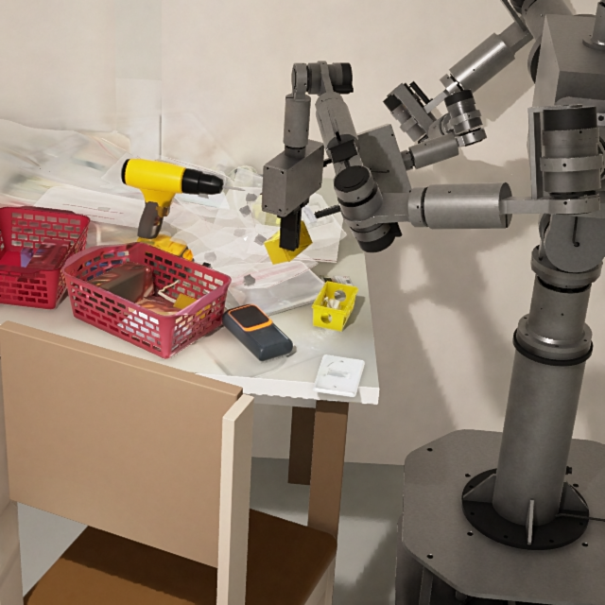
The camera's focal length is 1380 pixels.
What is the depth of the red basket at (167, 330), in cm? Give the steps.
Physical size ≈ 28.7 cm
Opposite edges: (64, 265), (219, 325)
Size in pixels = √((219 − 64)² + (325 − 265)²) = 166 px
Depth = focal length × physical size ÷ size in pixels = 1380 × 28.7 ÷ 166 = 238.6 cm
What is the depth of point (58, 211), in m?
2.571
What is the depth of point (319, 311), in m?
2.404
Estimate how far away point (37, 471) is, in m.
2.000
